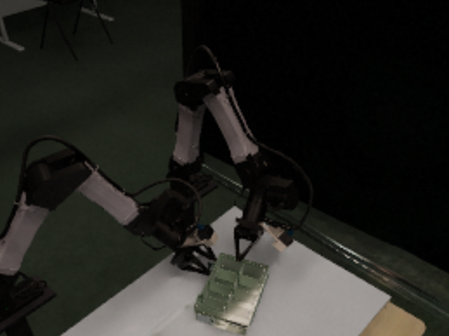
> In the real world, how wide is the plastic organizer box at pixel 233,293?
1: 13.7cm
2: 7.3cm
1
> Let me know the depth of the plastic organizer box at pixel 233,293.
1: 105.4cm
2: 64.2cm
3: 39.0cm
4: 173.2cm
1
